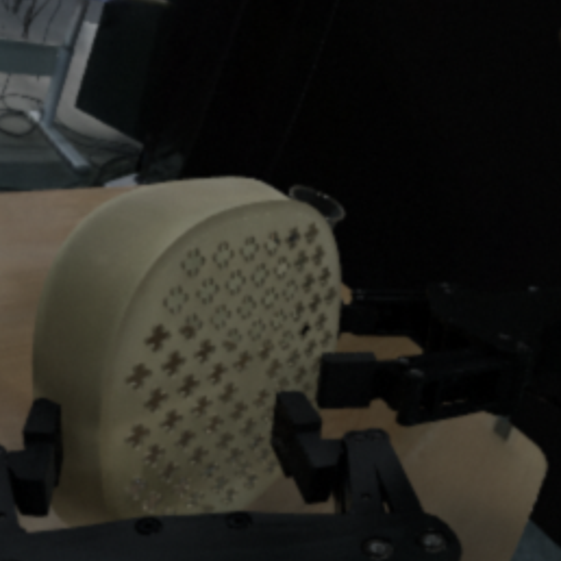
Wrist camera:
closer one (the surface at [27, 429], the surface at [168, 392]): the surface at [27, 429]
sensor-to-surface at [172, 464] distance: 15 cm
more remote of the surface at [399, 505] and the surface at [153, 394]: the surface at [153, 394]
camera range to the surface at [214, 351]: 15 cm
